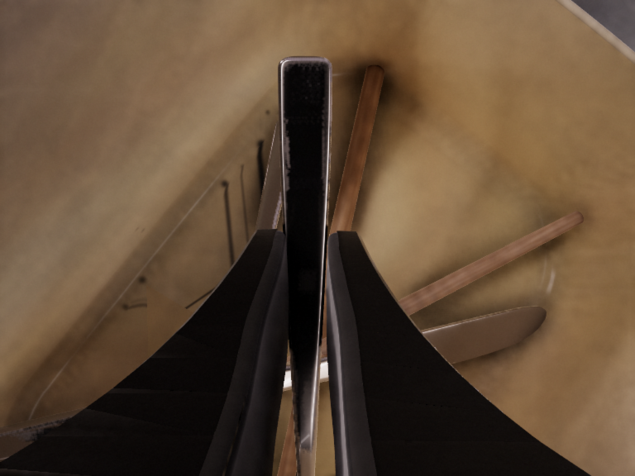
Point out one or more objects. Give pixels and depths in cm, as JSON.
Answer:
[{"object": "steel knife", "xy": [467, 336], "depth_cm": 21.6}, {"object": "brown wooden chopstick", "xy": [562, 226], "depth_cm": 21.4}, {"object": "metal utensil", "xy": [308, 74], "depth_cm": 9.6}]

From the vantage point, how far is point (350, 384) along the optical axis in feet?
0.21

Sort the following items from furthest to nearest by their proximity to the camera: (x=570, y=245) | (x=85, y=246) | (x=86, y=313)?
(x=570, y=245) → (x=86, y=313) → (x=85, y=246)

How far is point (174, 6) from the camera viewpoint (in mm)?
119

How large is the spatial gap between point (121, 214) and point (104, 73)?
6.6 cm

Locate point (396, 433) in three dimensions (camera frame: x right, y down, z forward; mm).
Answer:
(8, 20, 54)

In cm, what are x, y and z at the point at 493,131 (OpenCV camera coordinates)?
(7.3, -4.4, 22.1)

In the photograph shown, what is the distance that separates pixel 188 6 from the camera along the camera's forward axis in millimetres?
123

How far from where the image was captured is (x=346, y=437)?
0.06 meters

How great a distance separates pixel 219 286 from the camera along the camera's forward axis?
8.4cm

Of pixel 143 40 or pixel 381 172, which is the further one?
pixel 381 172

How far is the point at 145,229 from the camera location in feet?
0.66

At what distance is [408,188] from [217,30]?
11.8 centimetres

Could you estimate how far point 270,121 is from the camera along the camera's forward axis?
0.752 ft

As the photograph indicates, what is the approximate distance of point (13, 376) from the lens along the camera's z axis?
0.18 m

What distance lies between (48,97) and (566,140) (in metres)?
0.17

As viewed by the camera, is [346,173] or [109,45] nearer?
[109,45]

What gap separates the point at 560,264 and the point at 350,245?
0.17 meters
